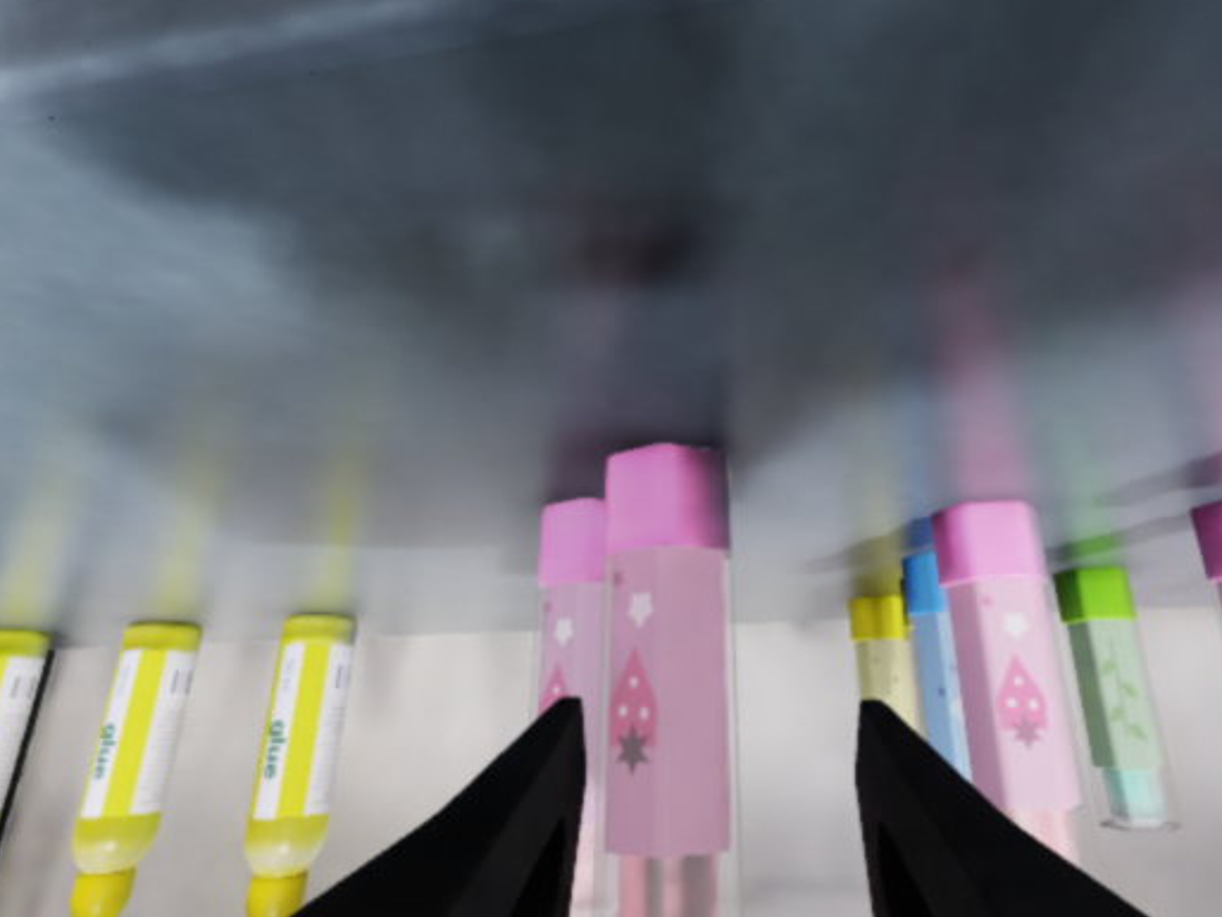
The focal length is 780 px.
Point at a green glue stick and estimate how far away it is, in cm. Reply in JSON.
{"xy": [1149, 806], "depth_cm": 22.7}
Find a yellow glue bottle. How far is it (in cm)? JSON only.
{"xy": [296, 749], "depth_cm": 30.4}
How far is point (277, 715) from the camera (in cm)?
30.9
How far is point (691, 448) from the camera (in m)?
0.13
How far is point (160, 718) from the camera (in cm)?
32.9
